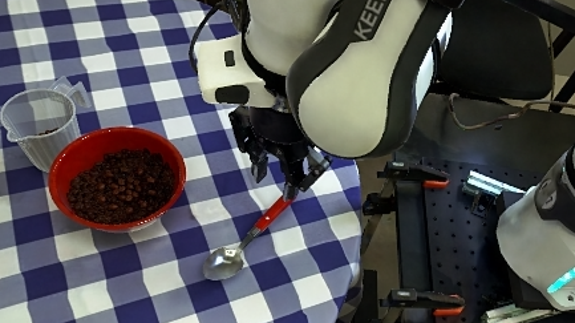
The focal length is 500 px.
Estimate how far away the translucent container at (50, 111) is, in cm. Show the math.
Real size: about 11.6 cm
Opposite edges: (19, 145), (79, 82)
Size in pixels = sqrt((79 - 19)^2 + (145 - 82)^2) = 87 px
Distance from the camera = focal length * real size / size in pixels = 500 * 11.6 / 87 = 66.7 cm
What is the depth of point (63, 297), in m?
0.601
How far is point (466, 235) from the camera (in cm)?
71.1
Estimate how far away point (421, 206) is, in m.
0.739
